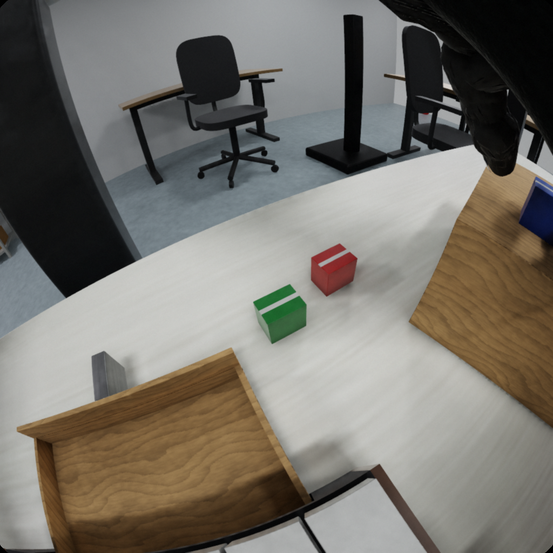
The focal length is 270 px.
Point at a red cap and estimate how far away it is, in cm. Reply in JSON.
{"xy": [337, 272], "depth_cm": 15.9}
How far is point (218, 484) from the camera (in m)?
0.093
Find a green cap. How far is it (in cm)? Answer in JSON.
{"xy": [276, 309], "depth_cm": 14.2}
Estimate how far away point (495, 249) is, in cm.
8.4
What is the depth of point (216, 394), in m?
0.125
